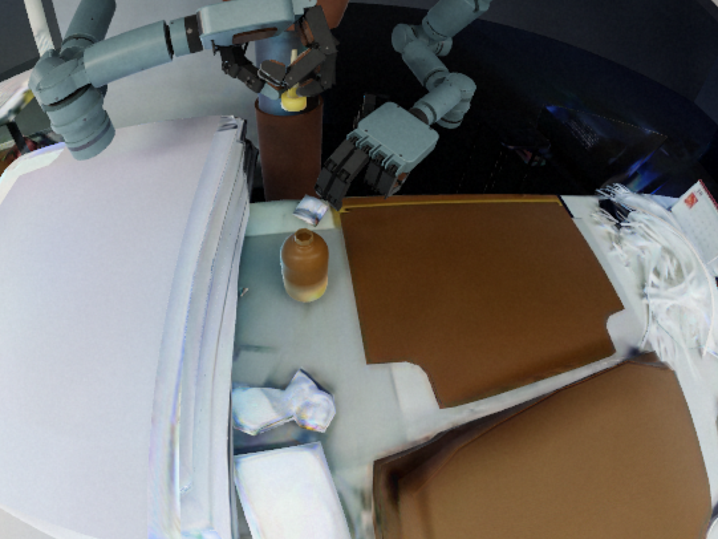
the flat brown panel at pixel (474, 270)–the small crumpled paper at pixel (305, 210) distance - 32 centimeters
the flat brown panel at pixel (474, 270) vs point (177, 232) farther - The flat brown panel at pixel (474, 270)
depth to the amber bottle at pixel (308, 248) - 45 centimeters
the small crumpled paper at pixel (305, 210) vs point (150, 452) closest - Point (150, 452)
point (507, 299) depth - 57 centimeters
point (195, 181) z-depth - 39 centimeters
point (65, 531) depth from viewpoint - 15 centimeters
